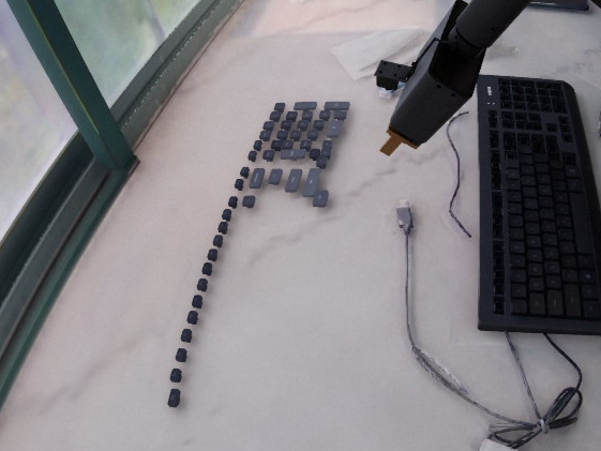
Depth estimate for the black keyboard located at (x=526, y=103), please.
About 29.2 inches.
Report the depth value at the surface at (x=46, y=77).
About 29.4 inches.
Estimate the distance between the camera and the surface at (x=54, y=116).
About 30.4 inches.
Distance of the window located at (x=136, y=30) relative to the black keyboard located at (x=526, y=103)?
About 24.4 inches.
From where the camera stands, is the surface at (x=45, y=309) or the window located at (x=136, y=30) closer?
The surface at (x=45, y=309).
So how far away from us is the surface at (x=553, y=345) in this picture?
About 20.3 inches.
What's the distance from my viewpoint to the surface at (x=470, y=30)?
About 19.1 inches.
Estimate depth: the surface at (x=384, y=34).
About 37.4 inches.
